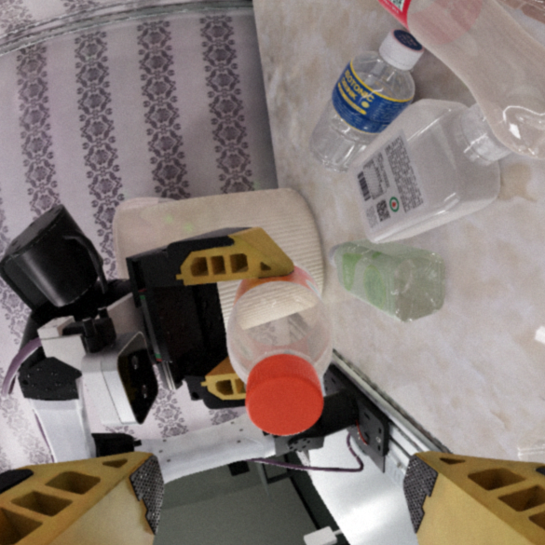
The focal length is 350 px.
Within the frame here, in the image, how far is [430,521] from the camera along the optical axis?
0.06 metres

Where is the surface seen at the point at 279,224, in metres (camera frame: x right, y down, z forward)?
(0.010, -0.071, 0.518)

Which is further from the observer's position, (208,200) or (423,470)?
(208,200)

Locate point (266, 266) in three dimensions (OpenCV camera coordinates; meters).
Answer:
(-0.003, -0.003, 0.198)

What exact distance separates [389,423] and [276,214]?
1.142ft

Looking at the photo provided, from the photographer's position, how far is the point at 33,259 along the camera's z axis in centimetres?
20.4

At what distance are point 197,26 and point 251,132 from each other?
272 mm

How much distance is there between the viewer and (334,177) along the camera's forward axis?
0.44m

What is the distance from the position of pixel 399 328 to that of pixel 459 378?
10.1 cm

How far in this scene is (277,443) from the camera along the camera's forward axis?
17.44 inches

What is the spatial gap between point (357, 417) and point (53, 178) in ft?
2.33

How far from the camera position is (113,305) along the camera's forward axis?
201mm

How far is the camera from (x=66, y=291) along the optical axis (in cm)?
22.7

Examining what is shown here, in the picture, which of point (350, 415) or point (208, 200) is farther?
point (208, 200)

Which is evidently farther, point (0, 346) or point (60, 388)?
point (0, 346)

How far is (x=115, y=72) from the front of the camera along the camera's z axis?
0.58 meters

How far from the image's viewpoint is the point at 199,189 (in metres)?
0.69

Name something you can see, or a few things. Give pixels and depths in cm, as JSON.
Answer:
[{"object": "clear plastic bottle", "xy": [416, 155], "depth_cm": 21.3}]
